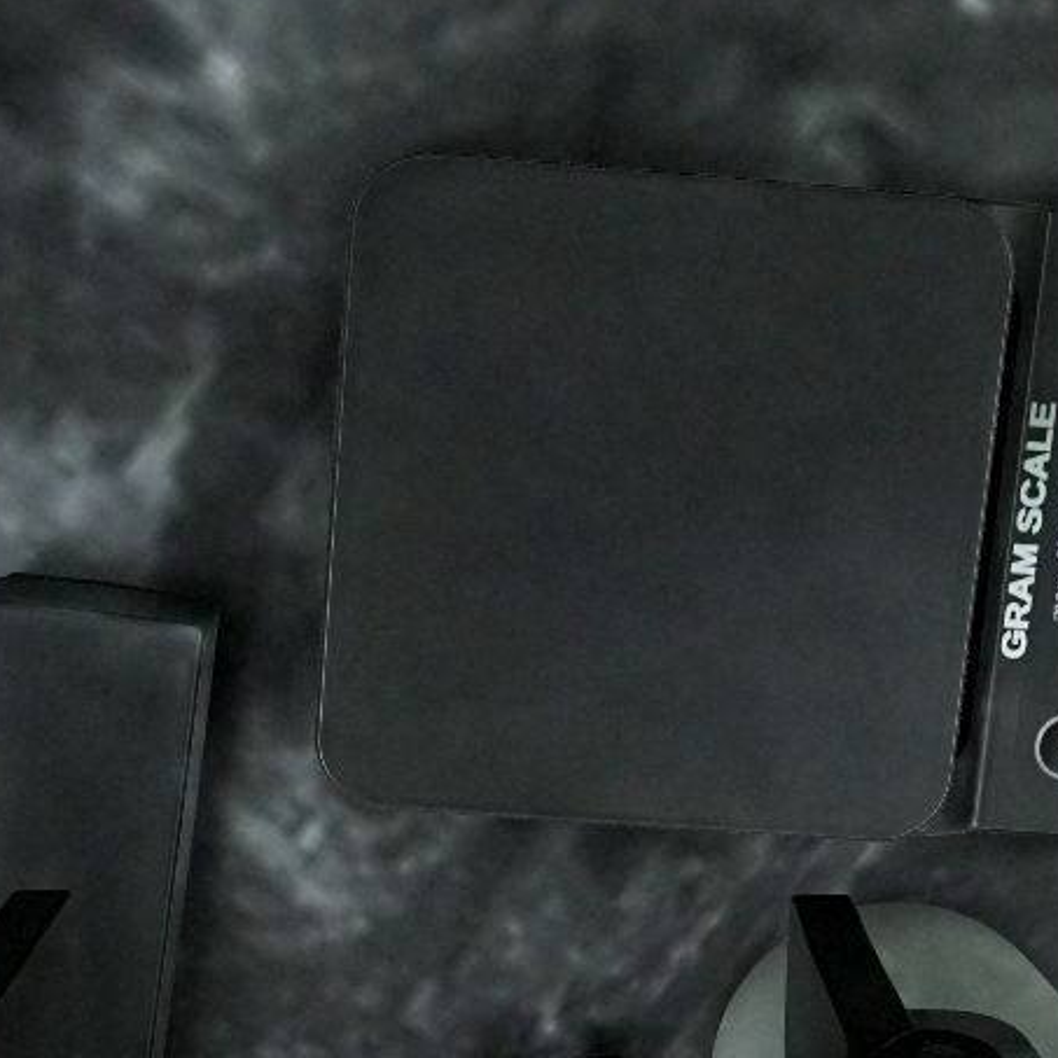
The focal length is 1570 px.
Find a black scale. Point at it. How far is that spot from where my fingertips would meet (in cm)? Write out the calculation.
Where the fingertips would meet: at (436, 929), depth ~ 20.7 cm
Black scale: at (858, 529), depth ~ 30.4 cm
Forward = object depth - fingertip depth = 30.4 - 20.7 = 9.7 cm
Right of the fingertips ~ 7.8 cm
Down from the fingertips ~ -5.1 cm
Distance = sqrt(forward**2 + right**2 + down**2) = sqrt(9.7**2 + 7.8**2 + (-5.1)**2) = 13.5 cm
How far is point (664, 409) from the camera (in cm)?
30.0
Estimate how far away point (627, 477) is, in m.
0.30
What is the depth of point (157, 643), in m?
0.30
